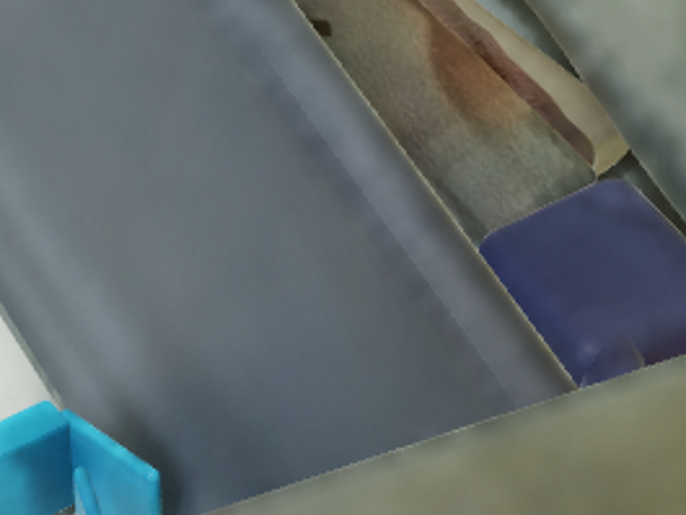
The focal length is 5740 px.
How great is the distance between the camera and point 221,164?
1.603 feet

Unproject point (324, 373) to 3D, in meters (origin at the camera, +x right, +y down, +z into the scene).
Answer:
(-0.002, 0.010, 0.476)

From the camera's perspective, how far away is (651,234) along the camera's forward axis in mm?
514

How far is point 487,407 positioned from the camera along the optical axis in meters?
0.453

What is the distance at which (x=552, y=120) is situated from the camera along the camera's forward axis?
53.5 centimetres

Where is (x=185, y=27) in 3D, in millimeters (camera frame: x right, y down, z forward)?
(-14, -20, 492)

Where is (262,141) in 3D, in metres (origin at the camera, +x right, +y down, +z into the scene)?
(-0.007, -0.010, 0.482)

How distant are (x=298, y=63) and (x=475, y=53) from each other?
0.210ft

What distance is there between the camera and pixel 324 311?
1.558 ft

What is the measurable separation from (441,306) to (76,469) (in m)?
0.052

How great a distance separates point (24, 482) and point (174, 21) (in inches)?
1.71

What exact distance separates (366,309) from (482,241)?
0.150 ft

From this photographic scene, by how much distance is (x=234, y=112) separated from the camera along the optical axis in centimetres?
48.6

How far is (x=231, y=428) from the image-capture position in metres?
0.491

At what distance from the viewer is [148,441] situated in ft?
1.661

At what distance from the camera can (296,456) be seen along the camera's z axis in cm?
48.2

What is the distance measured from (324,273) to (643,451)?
0.171 m

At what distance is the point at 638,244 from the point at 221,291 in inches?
1.70
